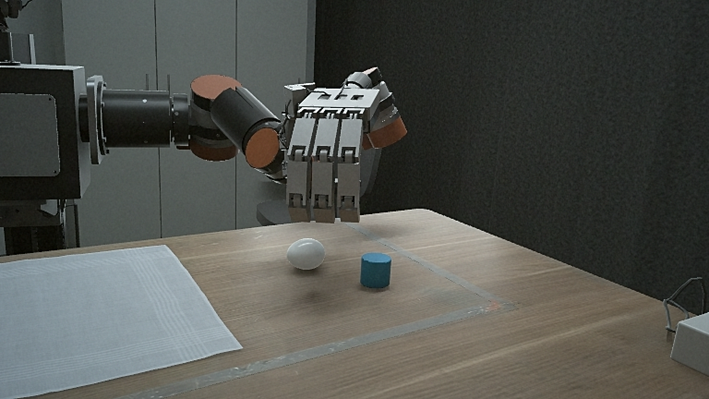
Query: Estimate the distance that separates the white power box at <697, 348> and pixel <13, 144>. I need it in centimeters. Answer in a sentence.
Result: Pixel <13, 144> lies at a distance from the white power box at <697, 348> of about 127 centimeters.
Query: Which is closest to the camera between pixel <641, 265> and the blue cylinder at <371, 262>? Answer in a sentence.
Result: Looking at pixel <641, 265> and the blue cylinder at <371, 262>, what sits nearer the lens is the blue cylinder at <371, 262>.
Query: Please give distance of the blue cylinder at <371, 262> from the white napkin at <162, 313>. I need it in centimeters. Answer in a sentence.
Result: The distance from the blue cylinder at <371, 262> to the white napkin at <162, 313> is 28 centimeters.
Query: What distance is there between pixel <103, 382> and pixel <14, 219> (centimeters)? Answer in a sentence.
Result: distance from pixel <103, 382> to pixel <14, 219> is roughly 111 centimeters
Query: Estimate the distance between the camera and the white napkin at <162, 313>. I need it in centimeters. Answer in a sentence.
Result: The white napkin at <162, 313> has a depth from the camera of 73 centimeters.
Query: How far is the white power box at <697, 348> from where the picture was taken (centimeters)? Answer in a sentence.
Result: The distance from the camera to the white power box at <697, 348> comes out to 65 centimeters.
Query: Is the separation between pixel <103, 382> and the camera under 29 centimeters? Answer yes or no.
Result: no
